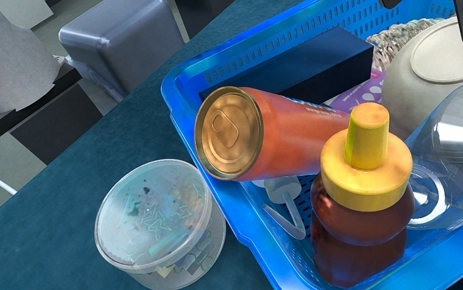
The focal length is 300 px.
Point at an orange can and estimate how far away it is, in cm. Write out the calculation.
Pixel: (245, 149)
Endpoints: (257, 180), (279, 95)
Size in the image = sqrt((279 - 257)^2 + (180 - 95)^2) = 88 px
Physical size ≈ 5.2 cm
Distance = focal length * physical size / size in the image = 300 * 5.2 / 88 = 17.7 cm
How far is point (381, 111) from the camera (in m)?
0.12
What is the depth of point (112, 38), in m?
0.60
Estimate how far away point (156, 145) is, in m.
0.39
